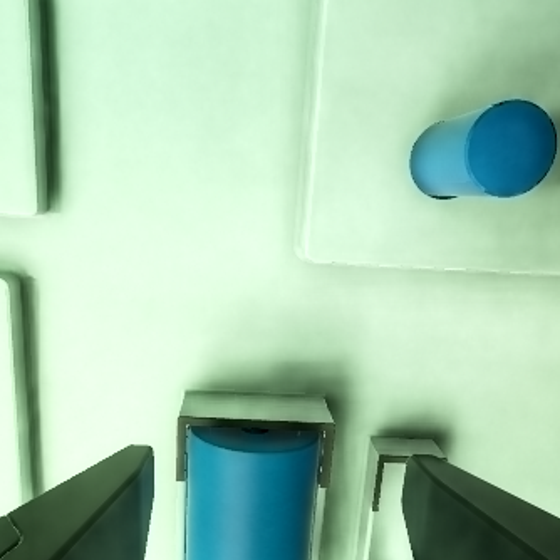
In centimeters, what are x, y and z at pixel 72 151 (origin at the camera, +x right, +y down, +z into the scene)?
(-5.2, -3.0, 15.8)

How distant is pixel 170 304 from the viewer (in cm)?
16.4

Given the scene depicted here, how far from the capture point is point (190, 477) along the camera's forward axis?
14.7cm

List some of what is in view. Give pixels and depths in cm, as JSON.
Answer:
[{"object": "thick blue cylinder", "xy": [238, 498], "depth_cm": 13.8}]

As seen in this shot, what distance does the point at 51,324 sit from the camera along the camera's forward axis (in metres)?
0.163

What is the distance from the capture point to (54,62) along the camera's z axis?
0.510 ft

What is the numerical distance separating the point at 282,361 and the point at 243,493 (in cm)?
4.2

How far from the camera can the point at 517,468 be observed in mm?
177

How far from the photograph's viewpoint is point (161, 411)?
0.551 feet

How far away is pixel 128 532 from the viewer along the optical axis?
81 mm

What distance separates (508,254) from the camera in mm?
154

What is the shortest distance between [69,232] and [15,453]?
6.1 cm

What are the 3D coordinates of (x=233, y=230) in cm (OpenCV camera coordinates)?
(-1.2, -1.1, 16.3)
